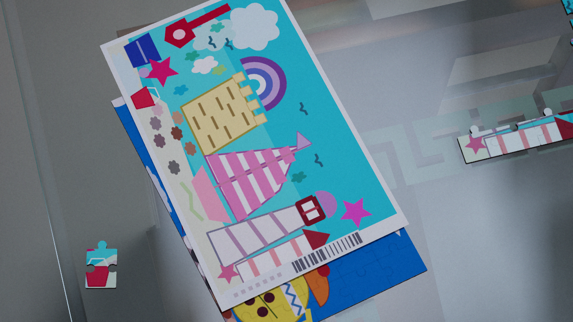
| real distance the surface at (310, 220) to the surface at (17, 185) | 52.4 centimeters |
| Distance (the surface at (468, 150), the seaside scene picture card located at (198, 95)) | 14.4 centimeters |
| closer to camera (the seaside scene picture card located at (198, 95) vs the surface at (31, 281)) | the seaside scene picture card located at (198, 95) |
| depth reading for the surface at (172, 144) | 66.1 centimeters |
